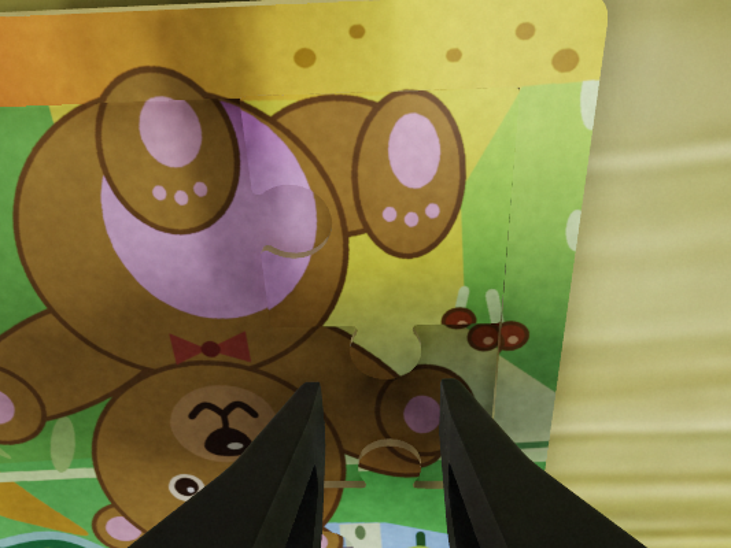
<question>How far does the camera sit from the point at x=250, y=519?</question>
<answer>6.8 centimetres.</answer>
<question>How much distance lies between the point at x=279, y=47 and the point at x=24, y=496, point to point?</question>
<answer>11.6 centimetres.</answer>
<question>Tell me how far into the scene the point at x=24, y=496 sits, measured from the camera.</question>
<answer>14.2 centimetres.</answer>
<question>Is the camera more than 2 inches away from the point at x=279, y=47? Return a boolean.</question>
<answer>True</answer>
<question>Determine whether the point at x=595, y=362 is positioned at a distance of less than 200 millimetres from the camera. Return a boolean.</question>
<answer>True</answer>
